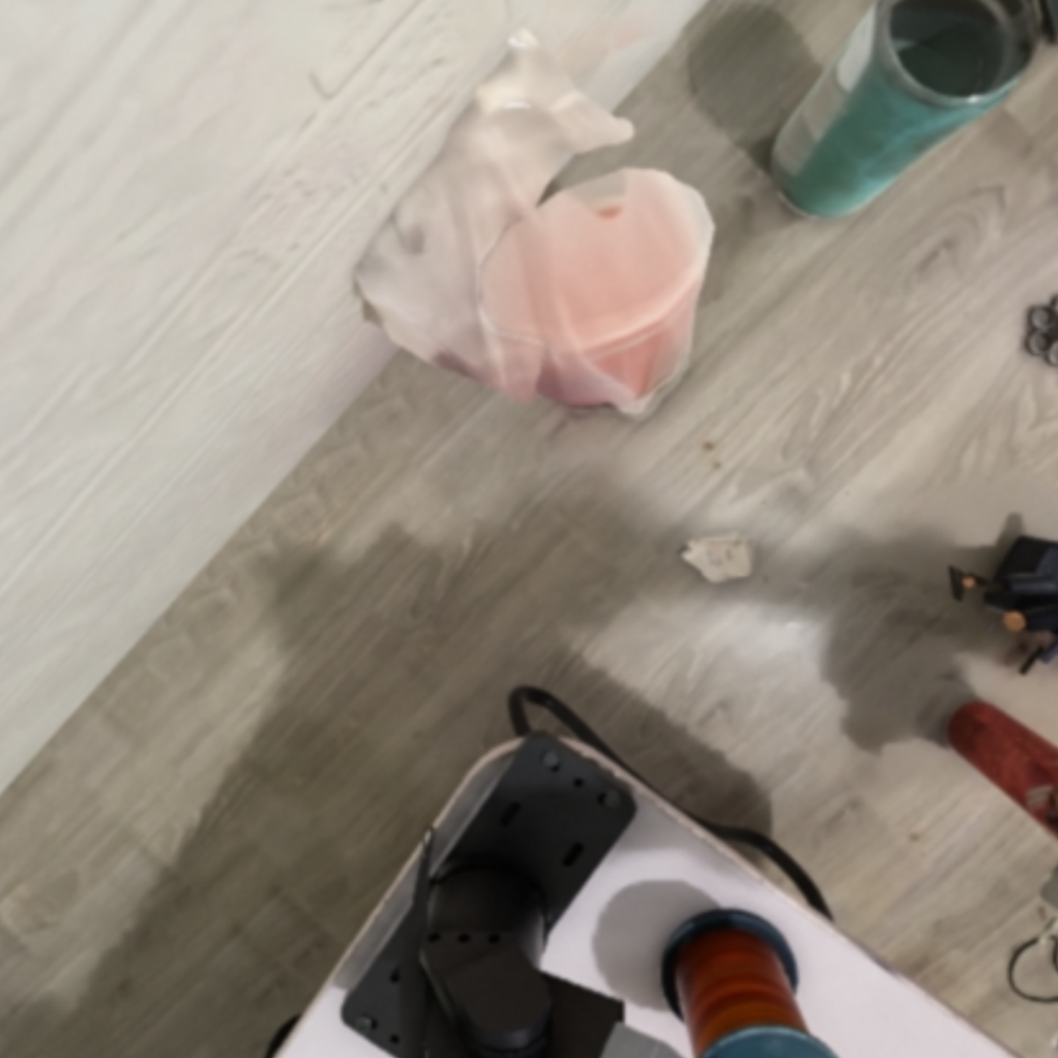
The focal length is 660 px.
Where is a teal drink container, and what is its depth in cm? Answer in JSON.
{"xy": [928, 78], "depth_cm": 47.4}
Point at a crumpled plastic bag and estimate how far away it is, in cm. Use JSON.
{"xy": [518, 301], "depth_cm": 40.5}
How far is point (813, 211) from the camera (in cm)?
56.9
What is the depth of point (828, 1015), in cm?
37.2
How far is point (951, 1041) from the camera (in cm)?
37.0
